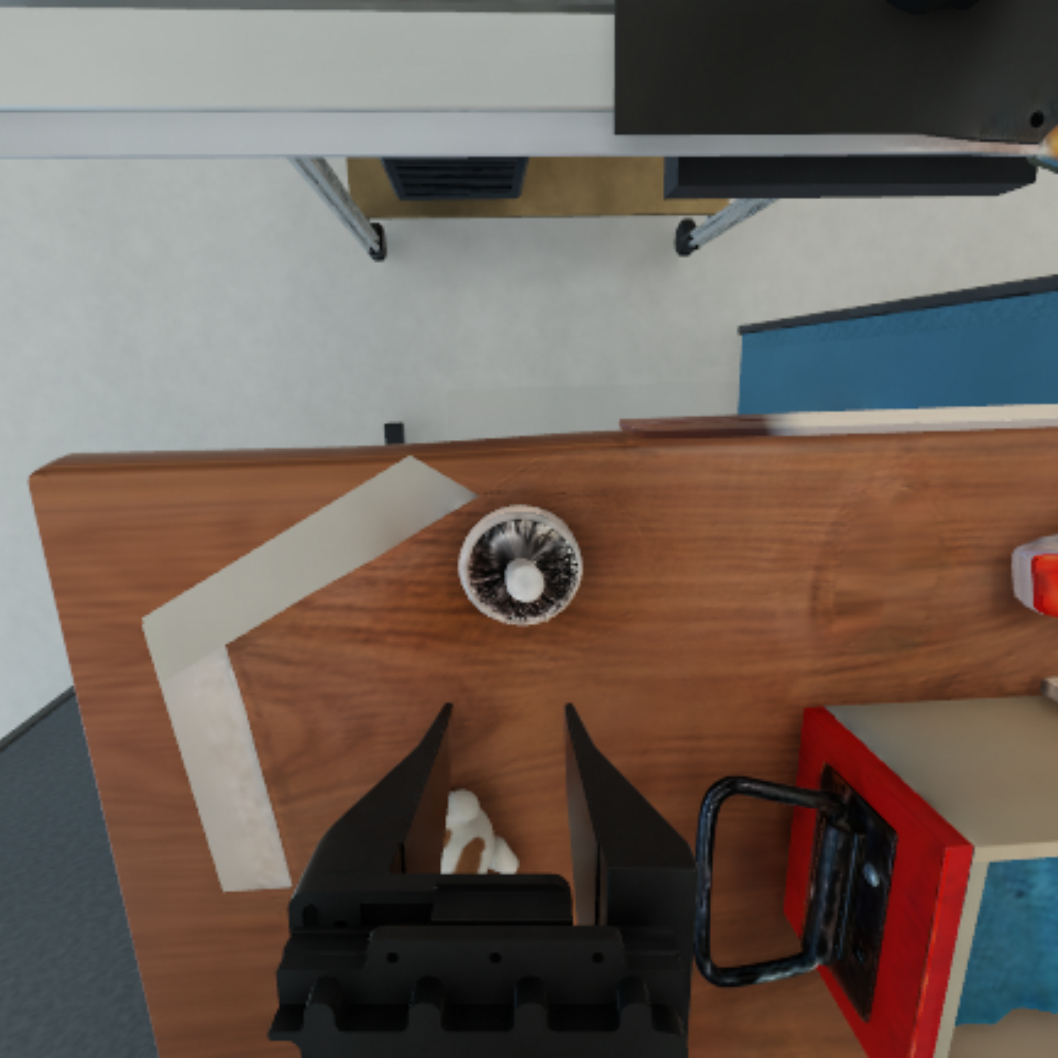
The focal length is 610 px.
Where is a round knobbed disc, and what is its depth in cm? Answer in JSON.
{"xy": [515, 584], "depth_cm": 21.5}
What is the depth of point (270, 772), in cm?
26.5
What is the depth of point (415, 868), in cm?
15.4
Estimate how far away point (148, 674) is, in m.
0.250
